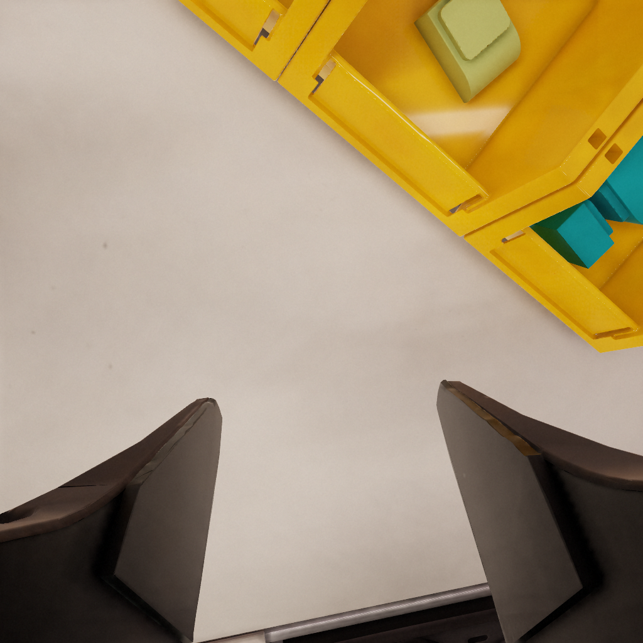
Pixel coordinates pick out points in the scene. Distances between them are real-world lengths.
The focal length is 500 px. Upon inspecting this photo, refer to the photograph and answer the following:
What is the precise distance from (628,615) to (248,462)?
0.272 metres

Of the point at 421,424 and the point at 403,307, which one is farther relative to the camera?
the point at 421,424

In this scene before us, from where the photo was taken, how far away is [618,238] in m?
0.307

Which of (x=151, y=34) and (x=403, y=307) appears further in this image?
(x=403, y=307)

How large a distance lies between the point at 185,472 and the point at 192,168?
186 millimetres

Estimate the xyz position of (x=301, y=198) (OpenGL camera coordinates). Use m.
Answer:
(-0.011, 0.067, -0.271)

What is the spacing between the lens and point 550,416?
1.133ft

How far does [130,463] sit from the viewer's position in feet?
0.322

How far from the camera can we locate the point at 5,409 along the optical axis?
11.12 inches

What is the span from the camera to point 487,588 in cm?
39.4

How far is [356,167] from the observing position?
271mm

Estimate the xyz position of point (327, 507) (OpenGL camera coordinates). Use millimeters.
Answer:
(4, -127, -340)

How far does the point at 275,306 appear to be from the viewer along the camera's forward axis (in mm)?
289

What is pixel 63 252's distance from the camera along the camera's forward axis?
0.856 feet

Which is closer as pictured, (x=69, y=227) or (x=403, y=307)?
(x=69, y=227)

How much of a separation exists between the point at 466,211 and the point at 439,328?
85 mm

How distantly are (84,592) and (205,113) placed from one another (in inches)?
9.04
